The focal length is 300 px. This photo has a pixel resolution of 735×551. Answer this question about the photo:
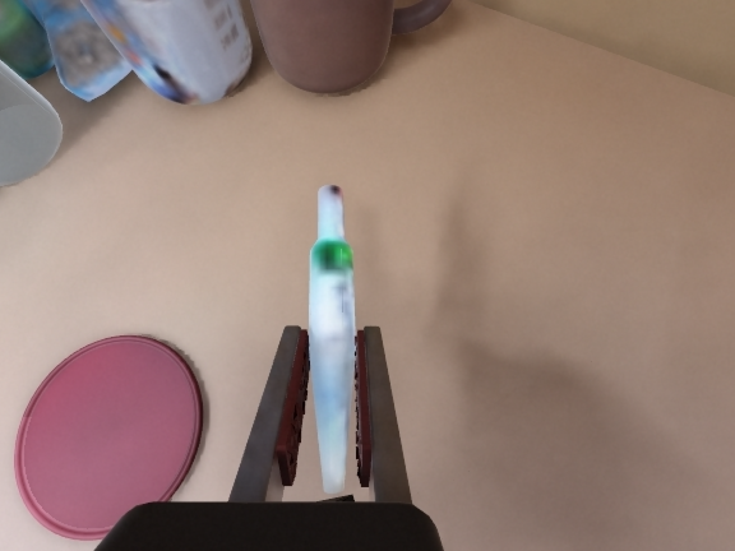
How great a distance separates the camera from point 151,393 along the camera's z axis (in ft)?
0.489

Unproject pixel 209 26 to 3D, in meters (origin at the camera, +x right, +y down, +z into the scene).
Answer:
(-0.091, -0.142, 0.166)

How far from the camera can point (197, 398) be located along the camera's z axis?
0.148 meters

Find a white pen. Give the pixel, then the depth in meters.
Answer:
(326, 361), 0.093 meters

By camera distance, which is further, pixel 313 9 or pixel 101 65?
pixel 101 65

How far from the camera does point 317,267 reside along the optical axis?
0.103 metres

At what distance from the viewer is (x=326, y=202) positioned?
0.112 m

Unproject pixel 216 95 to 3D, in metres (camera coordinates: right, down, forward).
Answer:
(-0.106, -0.124, 0.200)

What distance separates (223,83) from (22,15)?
143 mm

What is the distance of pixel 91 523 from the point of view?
13.2 cm

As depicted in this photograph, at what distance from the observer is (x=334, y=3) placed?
0.502 feet

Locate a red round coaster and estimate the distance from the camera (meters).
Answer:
(137, 452), 0.141 meters

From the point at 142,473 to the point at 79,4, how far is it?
29.0cm

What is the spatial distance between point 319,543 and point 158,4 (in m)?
0.224

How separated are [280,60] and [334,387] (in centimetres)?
20.2

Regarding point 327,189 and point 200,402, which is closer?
point 327,189

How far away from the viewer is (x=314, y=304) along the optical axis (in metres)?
0.100

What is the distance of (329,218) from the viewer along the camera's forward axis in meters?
0.110
